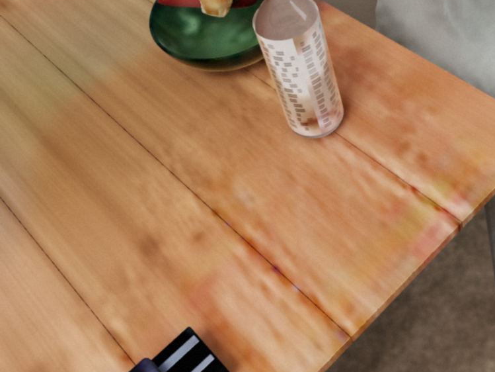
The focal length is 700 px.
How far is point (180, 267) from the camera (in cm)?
70.8
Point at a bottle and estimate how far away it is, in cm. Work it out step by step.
Position in the image: (293, 57)
Opposite edges: (270, 74), (329, 54)
Apparent size = √((329 − 270)² + (74 − 54)²) = 62 px
True size ≈ 6.4 cm
Distance from the camera = focal length × true size / apparent size = 700 × 6.4 / 62 = 72.3 cm
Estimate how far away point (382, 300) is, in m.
0.65
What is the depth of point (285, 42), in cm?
65.5
